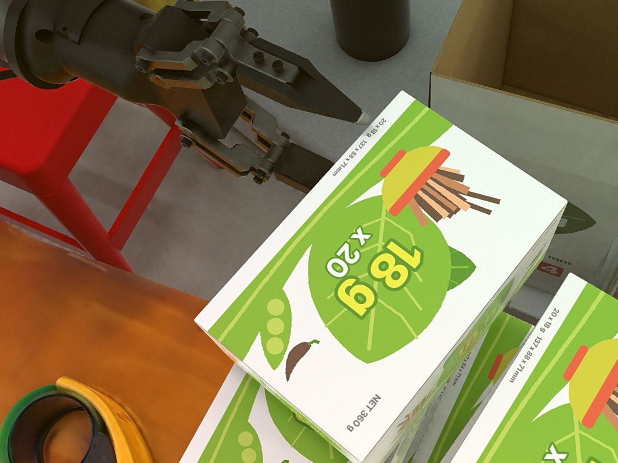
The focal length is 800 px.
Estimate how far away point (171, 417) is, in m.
0.753
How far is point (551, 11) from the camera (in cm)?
101.6
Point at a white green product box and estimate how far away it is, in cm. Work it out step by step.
Location: (327, 305)
Edges: (280, 400), (493, 151)
Size in the image = √((493 - 280)² + (400 - 151)²) = 328 px
True size ≈ 14.0 cm
Depth = focal length · true size / size in the image = 800 · 14.0 / 328 = 34.1 cm
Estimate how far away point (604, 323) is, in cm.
32.2
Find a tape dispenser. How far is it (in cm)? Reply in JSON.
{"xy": [33, 408], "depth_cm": 71.6}
